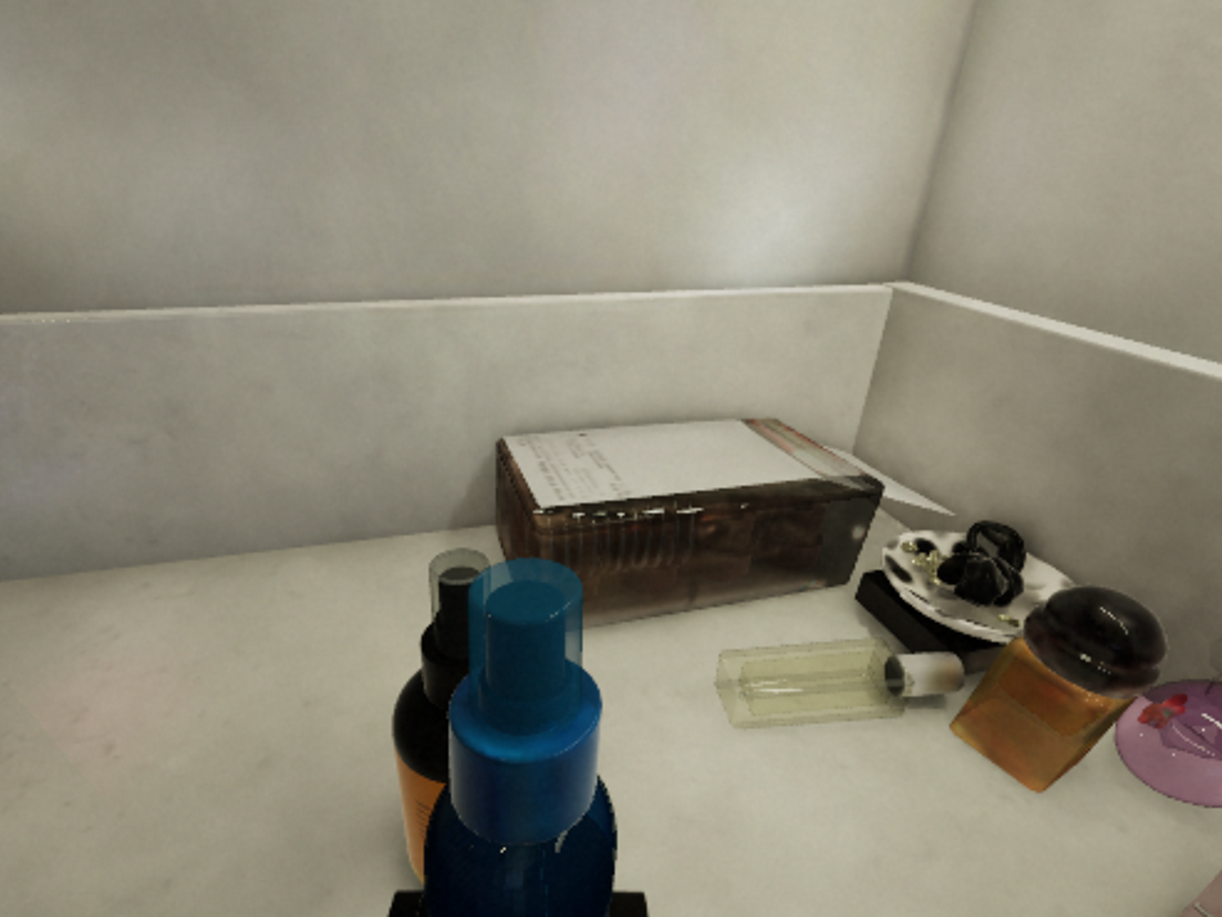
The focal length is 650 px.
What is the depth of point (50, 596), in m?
0.377
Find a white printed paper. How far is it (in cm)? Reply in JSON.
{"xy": [596, 474], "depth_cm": 36.9}
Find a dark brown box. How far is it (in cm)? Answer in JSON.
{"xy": [682, 568], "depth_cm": 35.0}
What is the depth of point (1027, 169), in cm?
37.7
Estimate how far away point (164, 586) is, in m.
0.387
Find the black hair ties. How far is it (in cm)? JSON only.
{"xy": [980, 588], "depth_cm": 32.3}
